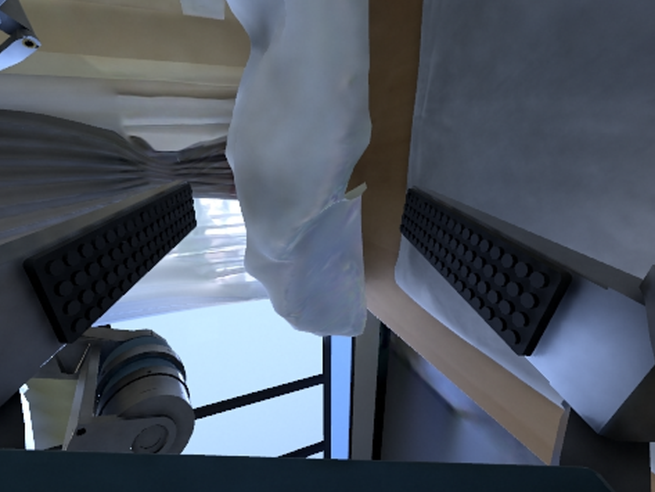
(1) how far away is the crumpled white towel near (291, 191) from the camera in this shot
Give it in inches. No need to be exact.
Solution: 4 inches
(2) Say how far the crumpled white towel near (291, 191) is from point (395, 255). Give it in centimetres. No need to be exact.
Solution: 27 centimetres
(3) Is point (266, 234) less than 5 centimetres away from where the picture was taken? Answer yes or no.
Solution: No
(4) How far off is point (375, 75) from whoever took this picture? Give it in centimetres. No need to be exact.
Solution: 34 centimetres
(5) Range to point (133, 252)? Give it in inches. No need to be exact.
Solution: 3 inches
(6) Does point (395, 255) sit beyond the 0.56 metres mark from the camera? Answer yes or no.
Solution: No
